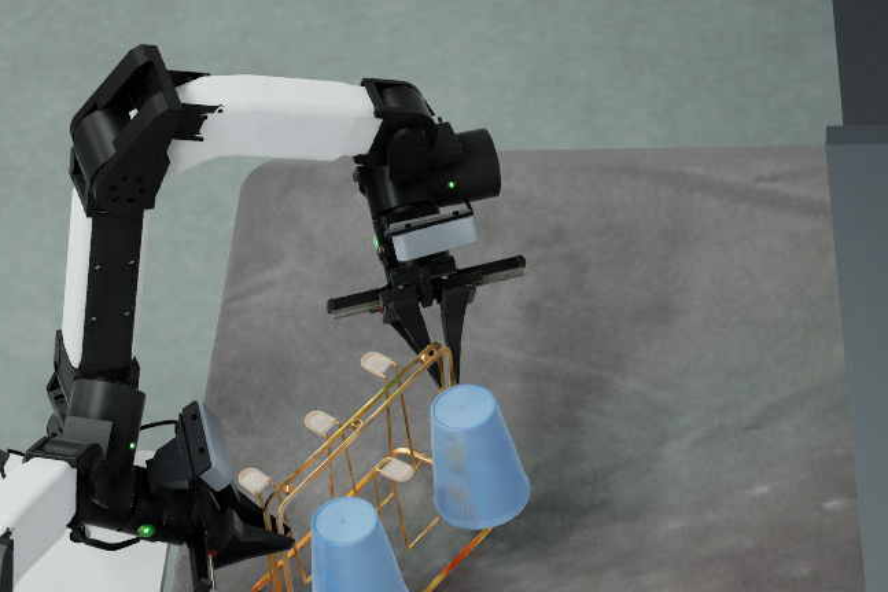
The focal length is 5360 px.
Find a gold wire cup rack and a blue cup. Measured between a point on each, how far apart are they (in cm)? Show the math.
Gold wire cup rack: at (327, 422), depth ≈ 455.8 cm
Blue cup: at (478, 445), depth ≈ 453.2 cm
Gap across the image ≈ 12.8 cm
Depth gap = 455.8 − 453.2 = 2.6 cm
Straight-line distance = √(gap across the image² + depth gap²) = √(12.8² + 2.6²) = 13.1 cm
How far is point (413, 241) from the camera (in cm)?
452.9
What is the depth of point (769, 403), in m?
4.712
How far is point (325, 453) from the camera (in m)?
4.748
